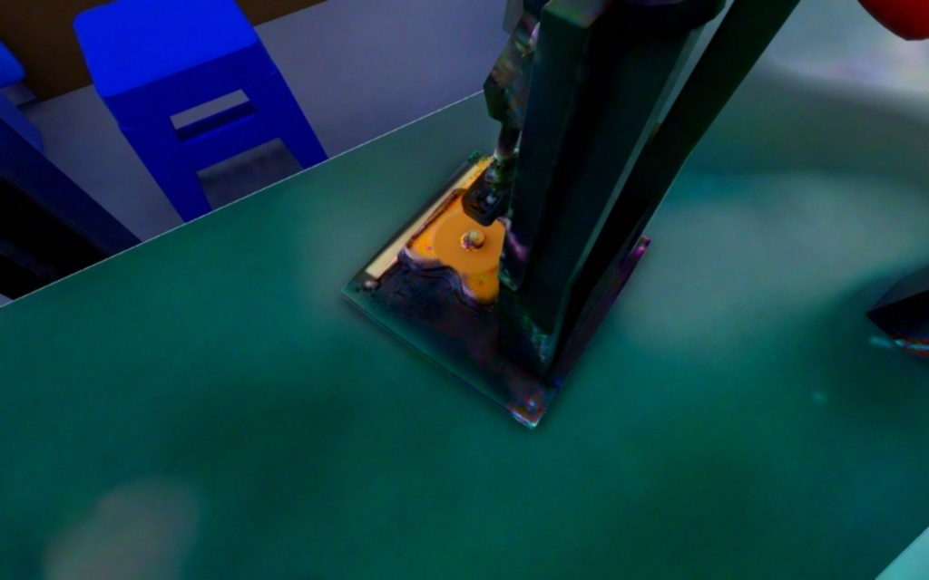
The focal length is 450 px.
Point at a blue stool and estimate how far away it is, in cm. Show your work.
Location: (209, 41)
Opposite edges: (121, 132), (267, 51)
Apparent size = √((267 - 121)² + (132 - 51)²) = 167 px
Physical size ≈ 27.2 cm
Depth = focal length × physical size / apparent size = 450 × 27.2 / 167 = 73.3 cm
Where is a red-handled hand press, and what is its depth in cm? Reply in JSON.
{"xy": [504, 293], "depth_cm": 19.0}
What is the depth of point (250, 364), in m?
0.259
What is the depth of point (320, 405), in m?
0.247
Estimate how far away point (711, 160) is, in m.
0.325
